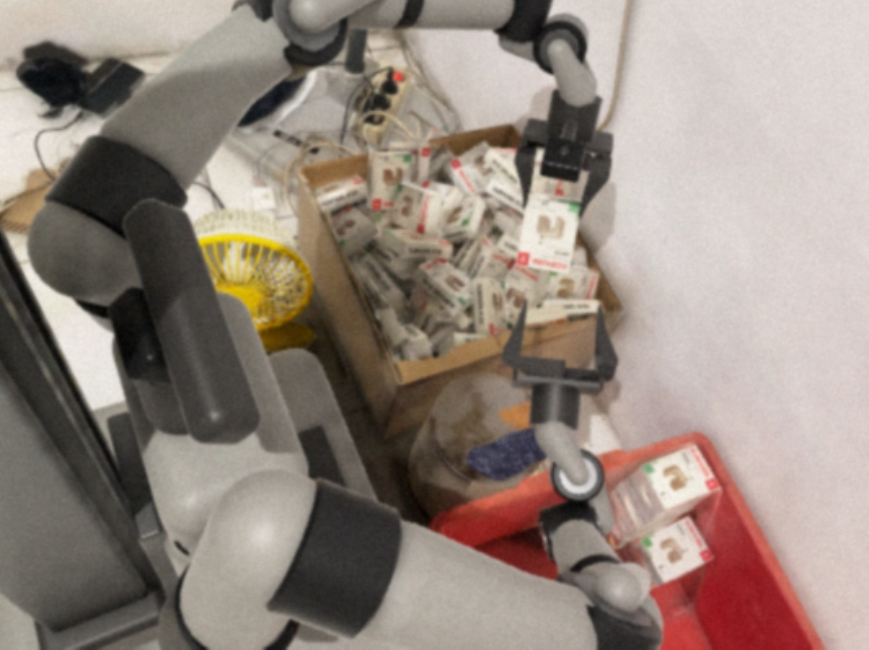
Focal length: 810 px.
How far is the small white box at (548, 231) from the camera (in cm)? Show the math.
Physical span ≈ 9.0 cm
Opposite edges: (542, 268), (555, 195)
Span in pixels = √((555 - 542)² + (268 - 195)²) = 74 px
Depth = focal length × physical span / span in pixels = 810 × 9.0 / 74 = 98.5 cm
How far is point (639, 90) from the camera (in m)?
1.096
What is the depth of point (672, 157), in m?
1.065
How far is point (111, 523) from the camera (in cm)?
66.6
